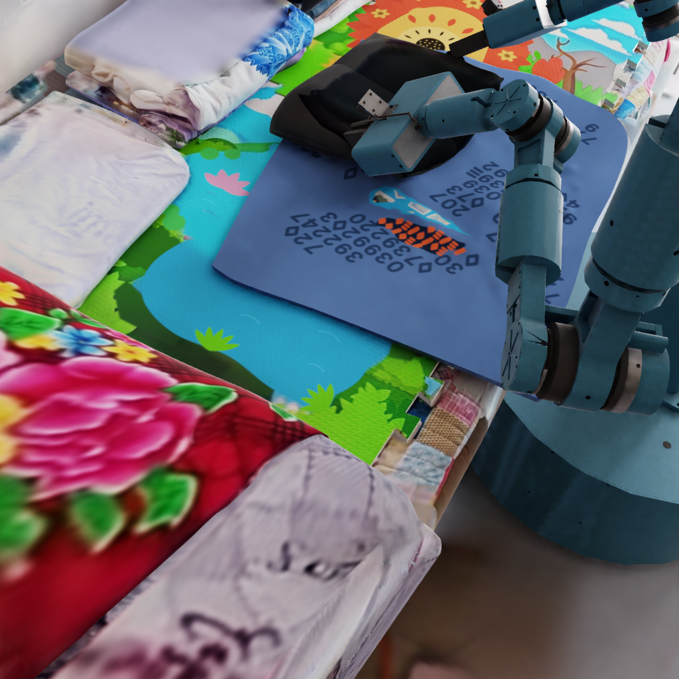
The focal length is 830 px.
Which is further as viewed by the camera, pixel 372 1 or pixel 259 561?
pixel 372 1

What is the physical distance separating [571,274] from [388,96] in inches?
15.44

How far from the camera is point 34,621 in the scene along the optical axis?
561mm

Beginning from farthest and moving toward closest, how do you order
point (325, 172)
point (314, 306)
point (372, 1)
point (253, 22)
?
point (372, 1) → point (253, 22) → point (325, 172) → point (314, 306)

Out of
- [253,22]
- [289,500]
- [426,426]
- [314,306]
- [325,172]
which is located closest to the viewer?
[289,500]

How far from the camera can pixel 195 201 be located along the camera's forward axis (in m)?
1.197

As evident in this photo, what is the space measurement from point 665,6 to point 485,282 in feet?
1.537

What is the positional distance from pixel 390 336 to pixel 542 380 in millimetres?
293

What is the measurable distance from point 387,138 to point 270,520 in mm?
517

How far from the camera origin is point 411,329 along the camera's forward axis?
42.14 inches

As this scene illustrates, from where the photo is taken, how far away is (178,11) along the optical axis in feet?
4.416

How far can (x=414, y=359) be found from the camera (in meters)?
1.054

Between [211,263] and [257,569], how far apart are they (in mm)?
527

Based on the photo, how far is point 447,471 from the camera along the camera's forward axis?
0.982m

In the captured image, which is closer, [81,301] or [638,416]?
[81,301]

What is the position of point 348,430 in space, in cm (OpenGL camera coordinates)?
(1.0, -10.7, -97.6)

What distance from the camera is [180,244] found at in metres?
1.144

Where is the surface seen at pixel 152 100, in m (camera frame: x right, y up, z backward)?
(-0.277, 0.354, -1.234)

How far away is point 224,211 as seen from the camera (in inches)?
46.87

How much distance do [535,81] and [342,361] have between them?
67.2 centimetres

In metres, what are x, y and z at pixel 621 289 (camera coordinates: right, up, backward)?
(0.245, 0.044, -0.724)

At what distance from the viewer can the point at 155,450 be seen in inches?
29.48

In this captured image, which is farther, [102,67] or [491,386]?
[102,67]
